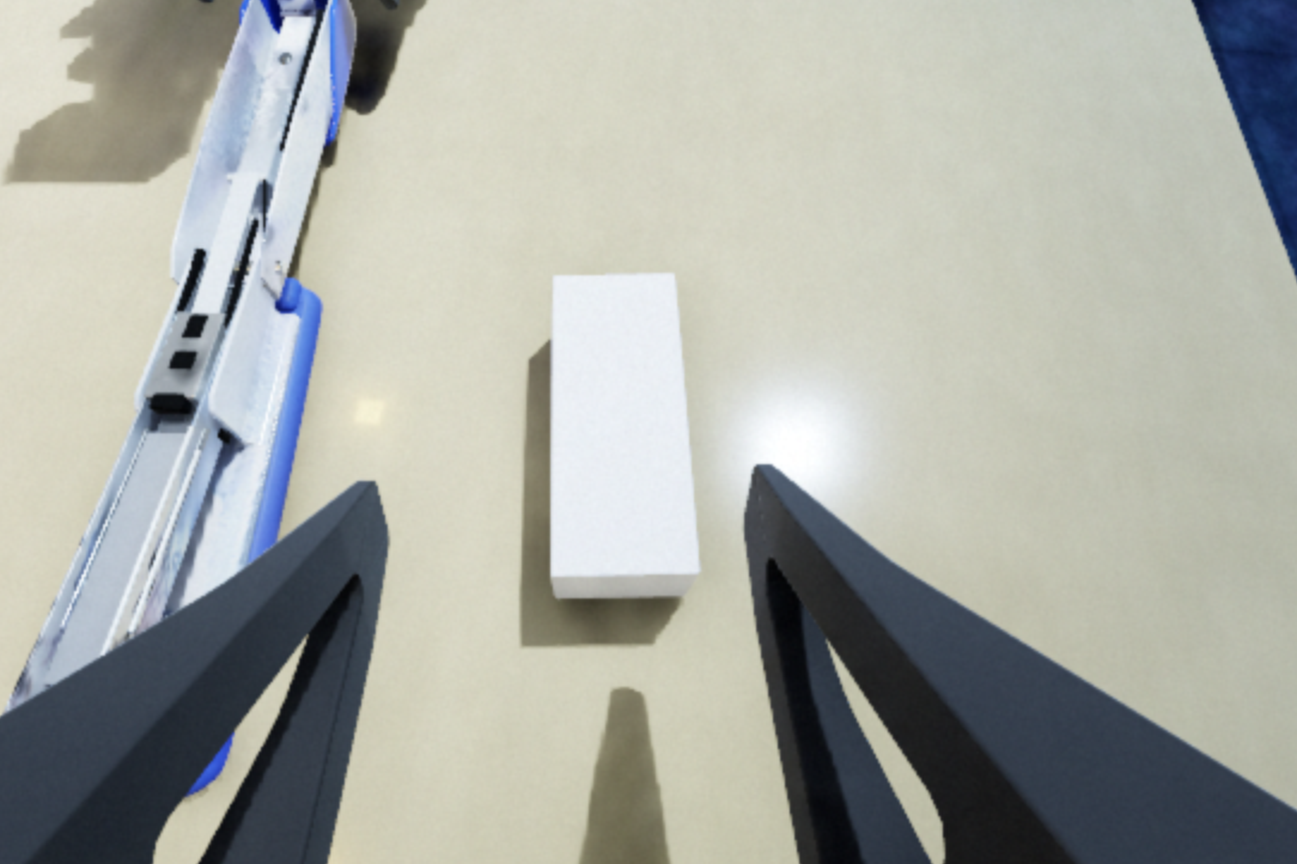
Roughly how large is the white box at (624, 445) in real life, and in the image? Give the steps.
True size ≈ 7.7 cm
Endpoints: (624, 275), (624, 597)
Size in the image = 597 − 275 = 322 px
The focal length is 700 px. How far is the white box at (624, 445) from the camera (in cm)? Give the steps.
Depth = focal length × true size ÷ size in the image = 700 × 7.7 ÷ 322 = 16.7 cm
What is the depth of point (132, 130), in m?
0.23
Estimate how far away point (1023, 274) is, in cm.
20.3
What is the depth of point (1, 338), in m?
0.20
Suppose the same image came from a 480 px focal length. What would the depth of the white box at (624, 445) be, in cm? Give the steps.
Depth = focal length × true size ÷ size in the image = 480 × 7.7 ÷ 322 = 11.5 cm
